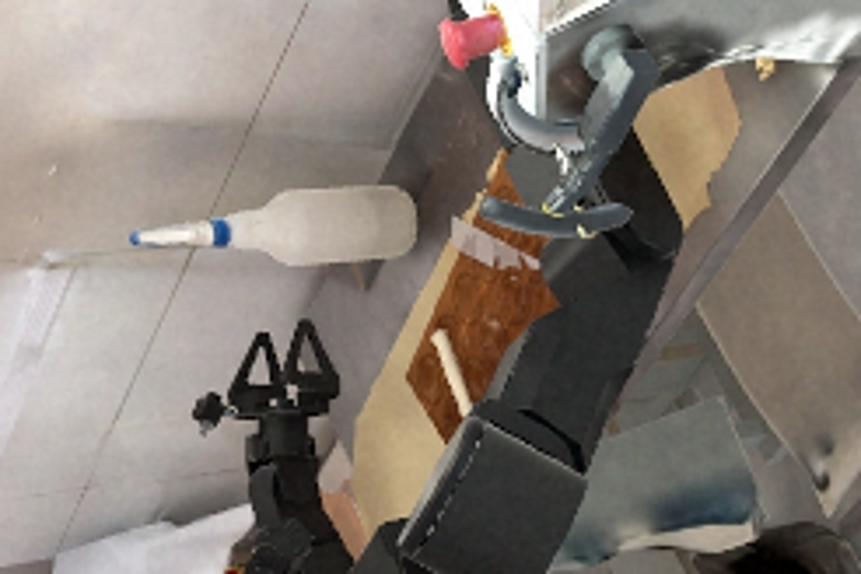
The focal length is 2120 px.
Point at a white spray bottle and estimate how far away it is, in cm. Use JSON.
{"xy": [323, 239], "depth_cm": 237.5}
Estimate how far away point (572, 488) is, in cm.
160.8
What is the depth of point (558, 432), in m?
1.674
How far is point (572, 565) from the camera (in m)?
2.573
